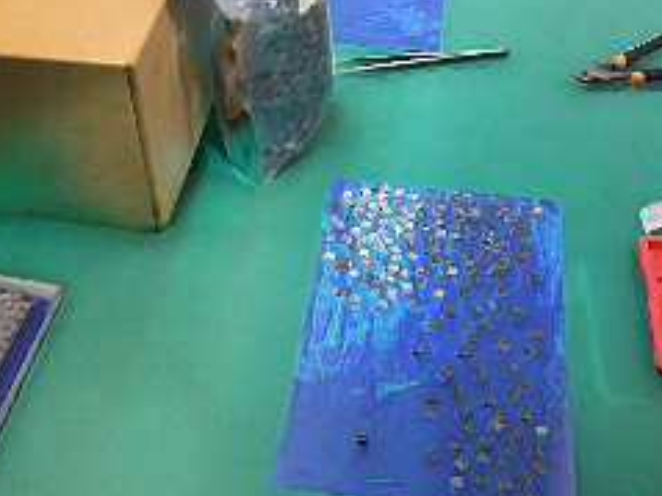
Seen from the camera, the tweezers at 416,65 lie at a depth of 28.8 in.
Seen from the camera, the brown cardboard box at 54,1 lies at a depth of 21.4 in.
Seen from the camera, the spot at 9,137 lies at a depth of 22.3 in.
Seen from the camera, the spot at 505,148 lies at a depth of 26.8 in.
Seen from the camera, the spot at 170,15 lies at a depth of 22.1 in.
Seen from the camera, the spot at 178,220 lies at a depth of 24.9 in.
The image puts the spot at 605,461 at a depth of 21.0 in.
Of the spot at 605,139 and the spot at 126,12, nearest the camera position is the spot at 126,12.
